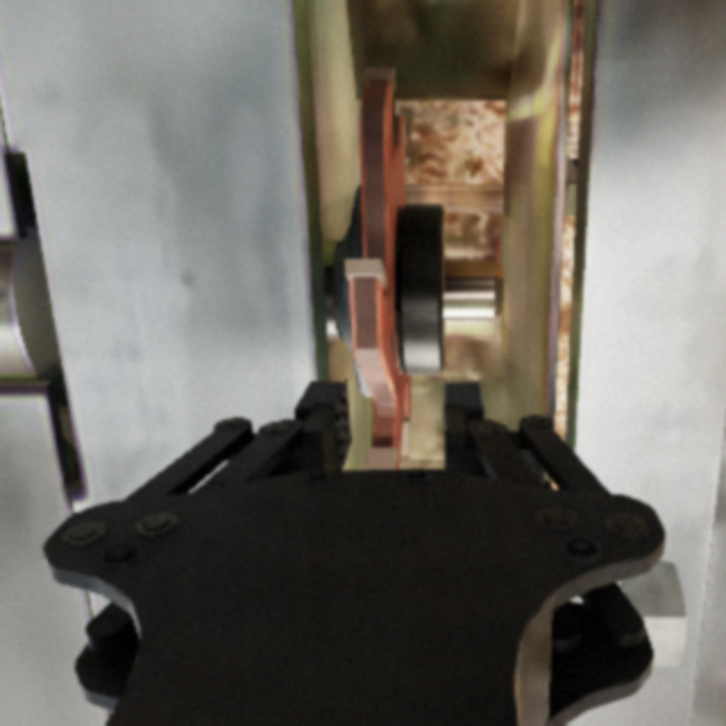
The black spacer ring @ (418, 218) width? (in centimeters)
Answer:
About 1.7 cm.
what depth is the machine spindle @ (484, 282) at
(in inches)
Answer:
About 10.6 in.
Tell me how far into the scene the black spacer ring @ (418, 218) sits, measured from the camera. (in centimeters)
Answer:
About 25.6 cm.
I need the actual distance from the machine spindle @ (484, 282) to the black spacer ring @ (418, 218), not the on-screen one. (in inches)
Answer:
About 1.4 in.
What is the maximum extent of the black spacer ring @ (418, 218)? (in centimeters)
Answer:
About 6.4 cm.
